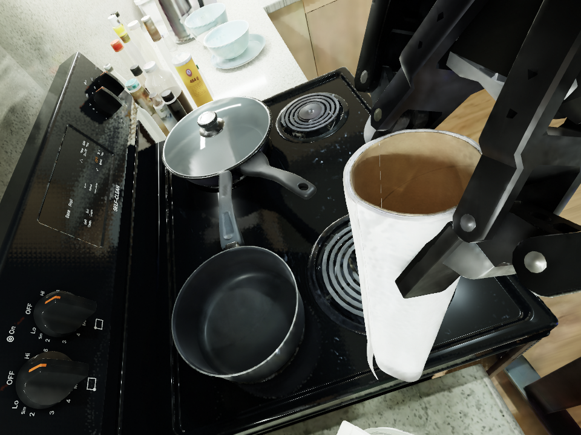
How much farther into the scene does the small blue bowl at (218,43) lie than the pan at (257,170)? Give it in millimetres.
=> 604 millimetres.
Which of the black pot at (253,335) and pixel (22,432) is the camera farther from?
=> The black pot at (253,335).
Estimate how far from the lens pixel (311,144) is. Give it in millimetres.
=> 761 millimetres.
